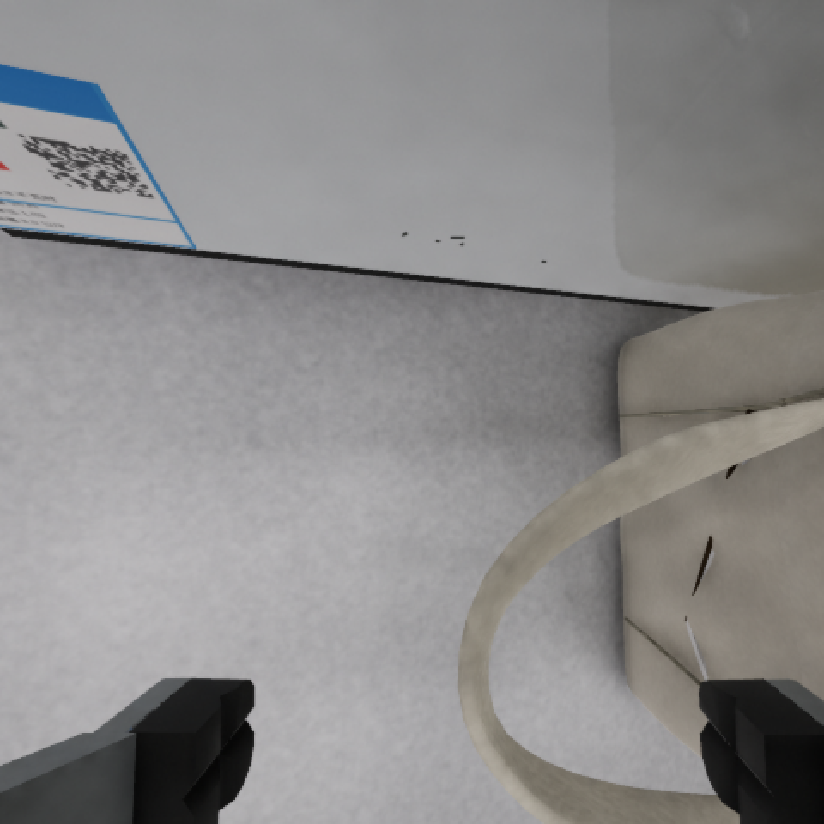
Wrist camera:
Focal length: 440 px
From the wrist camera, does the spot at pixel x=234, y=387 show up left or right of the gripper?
left
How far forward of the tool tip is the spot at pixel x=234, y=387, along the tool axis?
approximately 13.6 centimetres
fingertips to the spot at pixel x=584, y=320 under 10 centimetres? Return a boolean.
false
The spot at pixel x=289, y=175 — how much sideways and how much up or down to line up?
5.9 centimetres left; 13.4 centimetres up
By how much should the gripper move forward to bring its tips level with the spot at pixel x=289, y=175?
approximately 5.5 centimetres
